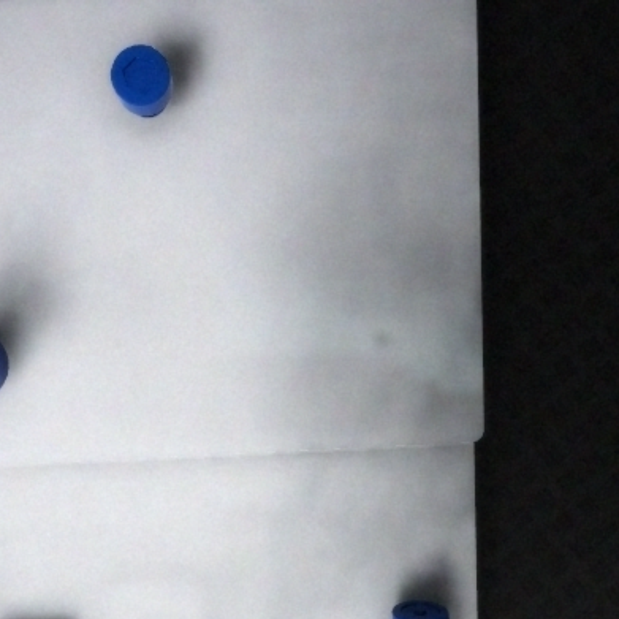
The depth of the small blue cylinder @ 135,73 is 14.5 cm.
The small blue cylinder @ 135,73 has a width of 1.3 cm.
